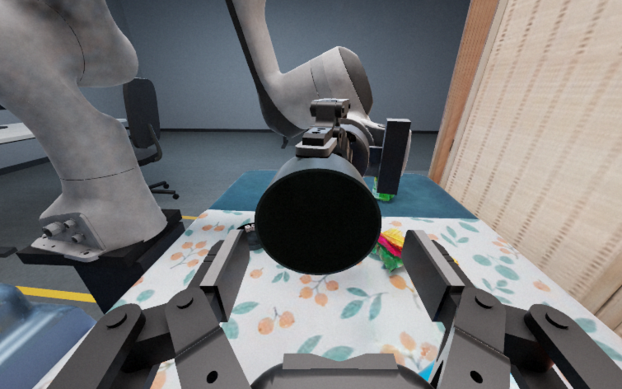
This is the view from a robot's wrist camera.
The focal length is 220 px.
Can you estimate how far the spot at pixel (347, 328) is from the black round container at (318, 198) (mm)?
The Euclidean distance from the black round container at (318, 198) to the spot at pixel (347, 328) measures 214 mm.
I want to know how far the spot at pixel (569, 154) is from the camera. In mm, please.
From the look of it, the spot at pixel (569, 154) is 442 mm from the camera.
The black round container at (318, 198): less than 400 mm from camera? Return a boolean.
True
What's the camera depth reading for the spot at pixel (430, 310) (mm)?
In camera coordinates, the spot at pixel (430, 310) has a depth of 91 mm.
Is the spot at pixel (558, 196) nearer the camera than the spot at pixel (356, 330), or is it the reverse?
In the comparison between the spot at pixel (558, 196) and the spot at pixel (356, 330), the closer to the camera is the spot at pixel (356, 330).
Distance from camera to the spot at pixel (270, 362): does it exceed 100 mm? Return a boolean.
True
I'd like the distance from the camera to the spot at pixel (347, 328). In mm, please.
Along the camera's viewing axis, the spot at pixel (347, 328) is 299 mm out.
